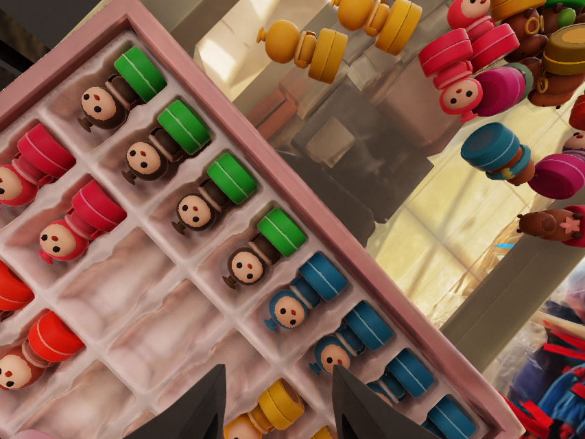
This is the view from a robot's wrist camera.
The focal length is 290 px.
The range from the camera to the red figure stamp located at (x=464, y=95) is 148mm.
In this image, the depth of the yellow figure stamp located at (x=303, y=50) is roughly 140mm.
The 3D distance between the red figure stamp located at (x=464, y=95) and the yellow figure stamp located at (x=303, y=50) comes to 82mm.
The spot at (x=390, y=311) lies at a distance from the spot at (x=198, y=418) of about 101mm.
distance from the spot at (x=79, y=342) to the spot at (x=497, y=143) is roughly 213mm
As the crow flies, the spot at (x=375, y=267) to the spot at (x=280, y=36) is 116mm.
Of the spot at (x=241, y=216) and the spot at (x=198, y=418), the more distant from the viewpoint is the spot at (x=241, y=216).
